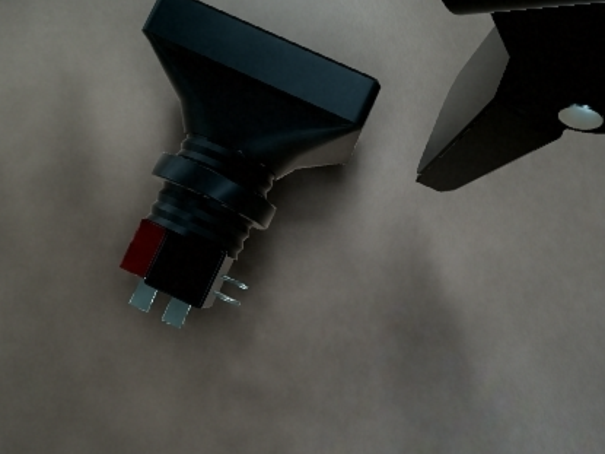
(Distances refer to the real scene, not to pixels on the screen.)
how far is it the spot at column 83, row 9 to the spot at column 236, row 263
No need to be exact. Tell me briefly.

That's roughly 8cm.

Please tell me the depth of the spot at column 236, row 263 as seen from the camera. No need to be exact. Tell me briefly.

Estimated at 14cm.

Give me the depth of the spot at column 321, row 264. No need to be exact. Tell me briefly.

It's 14cm away.

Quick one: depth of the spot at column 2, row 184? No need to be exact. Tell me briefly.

Maybe 14cm.

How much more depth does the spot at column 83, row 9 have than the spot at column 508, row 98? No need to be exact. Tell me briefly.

Roughly 8cm.

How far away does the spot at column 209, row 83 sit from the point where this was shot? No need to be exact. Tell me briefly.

I'd estimate 11cm.

